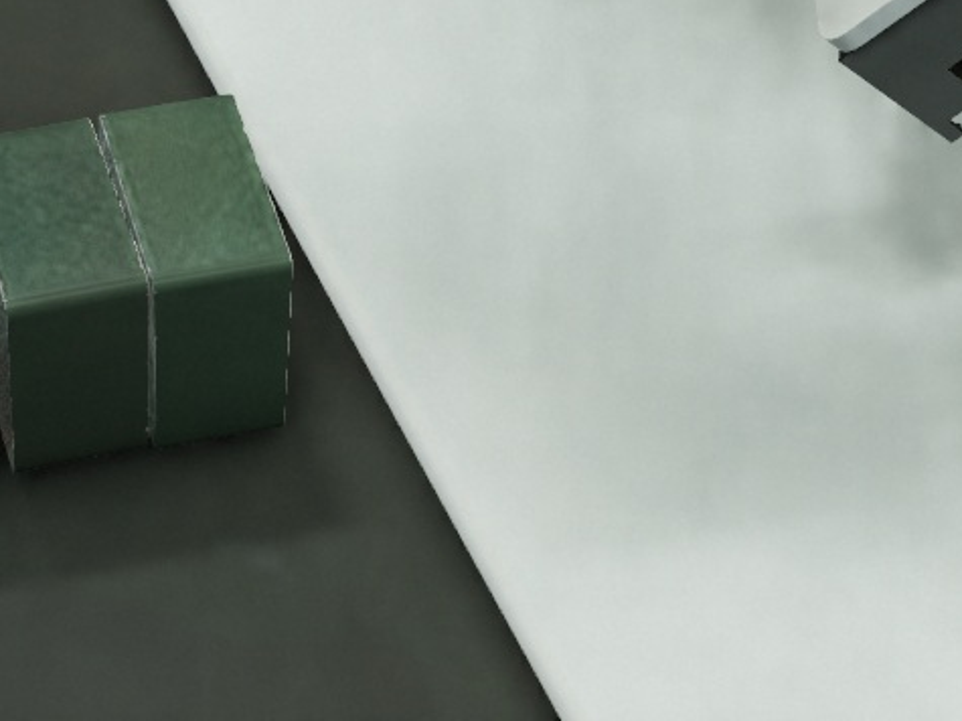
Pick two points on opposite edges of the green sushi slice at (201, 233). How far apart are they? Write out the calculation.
Actual size ≈ 5.1 cm
Opposite edges: (178, 101), (236, 435)
Size in the image = sqrt((236 - 178)^2 + (435 - 101)^2) = 339 px
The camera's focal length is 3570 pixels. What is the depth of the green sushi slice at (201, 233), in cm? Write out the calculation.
Depth = focal length * actual size / size in the image = 3570 * 5.1 / 339 = 53.7 cm
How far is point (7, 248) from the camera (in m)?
0.516
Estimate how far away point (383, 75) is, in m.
0.593
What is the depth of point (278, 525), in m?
0.530
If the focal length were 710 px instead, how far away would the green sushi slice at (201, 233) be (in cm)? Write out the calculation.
Depth = focal length * actual size / size in the image = 710 * 5.1 / 339 = 10.7 cm
